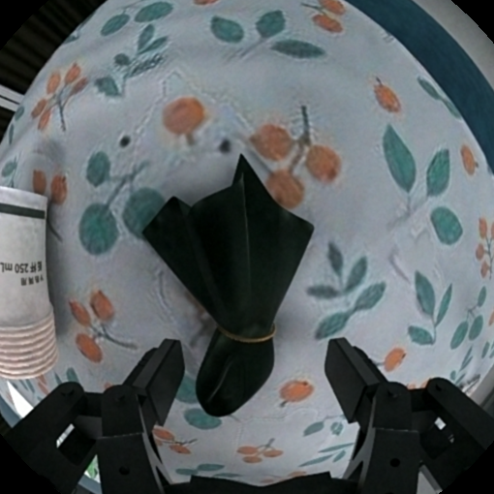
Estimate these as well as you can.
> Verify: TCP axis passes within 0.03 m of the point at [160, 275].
no
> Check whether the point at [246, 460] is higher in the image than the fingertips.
no
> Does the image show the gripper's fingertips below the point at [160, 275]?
yes
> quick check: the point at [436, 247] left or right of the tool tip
right
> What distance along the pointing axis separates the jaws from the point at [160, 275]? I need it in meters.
0.029
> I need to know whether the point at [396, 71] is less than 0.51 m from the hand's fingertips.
yes
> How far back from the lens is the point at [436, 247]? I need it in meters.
0.116
